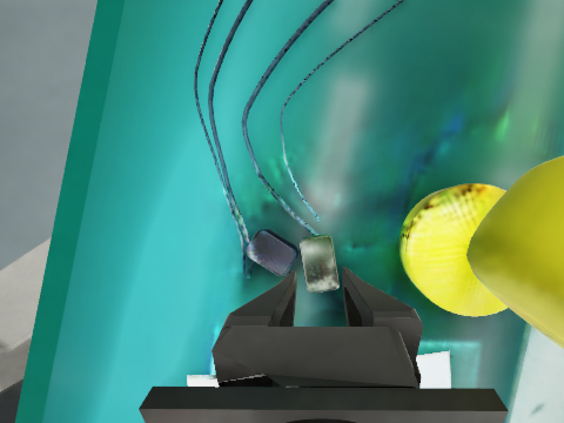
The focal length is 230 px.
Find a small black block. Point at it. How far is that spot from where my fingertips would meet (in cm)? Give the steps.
Where the fingertips would meet: pixel (319, 277), depth ≈ 17.0 cm
Small black block: pixel (282, 256), depth ≈ 17.6 cm
Ahead = object depth − fingertip depth = 17.6 − 17.0 = 0.6 cm
Right of the fingertips ≈ -2.8 cm
Down from the fingertips ≈ -1.3 cm
Distance = √(ahead² + right² + down²) = √(0.6² + (-2.8)² + (-1.3)²) = 3.1 cm
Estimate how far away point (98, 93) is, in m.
0.19
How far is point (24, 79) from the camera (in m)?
0.98
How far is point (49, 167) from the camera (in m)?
0.98
